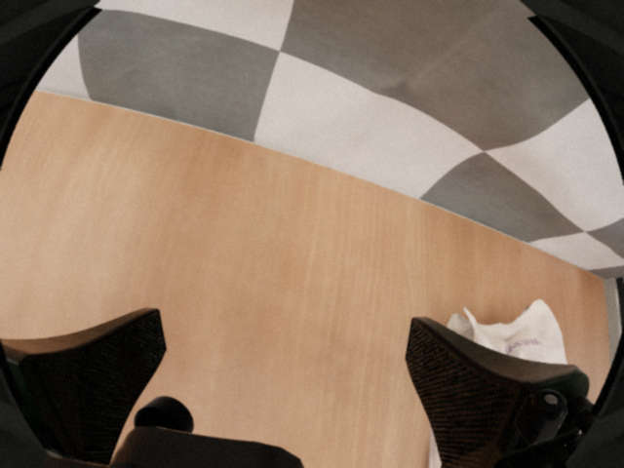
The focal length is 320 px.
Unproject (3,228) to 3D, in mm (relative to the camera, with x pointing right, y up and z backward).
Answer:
(-228, 4, -156)

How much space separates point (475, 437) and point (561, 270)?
1.247 ft

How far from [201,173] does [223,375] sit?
14.2 cm

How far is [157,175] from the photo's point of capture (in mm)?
210

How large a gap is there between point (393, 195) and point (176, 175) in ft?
0.58

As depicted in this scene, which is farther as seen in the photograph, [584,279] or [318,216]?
[584,279]

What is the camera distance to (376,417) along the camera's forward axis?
0.640 feet

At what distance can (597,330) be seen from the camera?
31.4cm

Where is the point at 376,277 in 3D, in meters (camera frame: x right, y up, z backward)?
(0.049, -0.033, -0.234)

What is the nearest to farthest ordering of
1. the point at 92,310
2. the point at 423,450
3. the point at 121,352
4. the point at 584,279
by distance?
the point at 121,352, the point at 92,310, the point at 423,450, the point at 584,279

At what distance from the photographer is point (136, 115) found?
0.22 metres

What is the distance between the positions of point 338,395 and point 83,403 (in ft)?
0.54

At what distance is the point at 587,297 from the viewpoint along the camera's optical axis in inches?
12.81

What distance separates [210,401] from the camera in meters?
0.17

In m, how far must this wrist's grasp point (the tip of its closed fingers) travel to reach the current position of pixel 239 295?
0.09

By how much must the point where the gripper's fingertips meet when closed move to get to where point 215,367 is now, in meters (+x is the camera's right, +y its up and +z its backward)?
(-0.048, -0.042, -0.060)

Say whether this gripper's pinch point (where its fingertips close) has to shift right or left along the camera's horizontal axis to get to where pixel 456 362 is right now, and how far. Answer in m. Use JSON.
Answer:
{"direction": "right", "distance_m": 0.052}

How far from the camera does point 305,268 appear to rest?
22.0 centimetres

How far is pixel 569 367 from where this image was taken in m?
0.05

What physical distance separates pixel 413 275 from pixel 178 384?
190 mm

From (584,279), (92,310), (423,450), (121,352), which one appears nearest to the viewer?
(121,352)

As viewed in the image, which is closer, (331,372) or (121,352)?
(121,352)

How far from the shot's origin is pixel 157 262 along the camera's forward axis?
0.622 ft

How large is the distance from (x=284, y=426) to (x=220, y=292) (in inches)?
3.81

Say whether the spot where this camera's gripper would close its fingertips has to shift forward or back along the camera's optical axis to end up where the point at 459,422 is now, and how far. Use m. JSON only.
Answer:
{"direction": "back", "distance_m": 0.049}

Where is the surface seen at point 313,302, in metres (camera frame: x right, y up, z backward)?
(0.001, -0.047, -0.213)
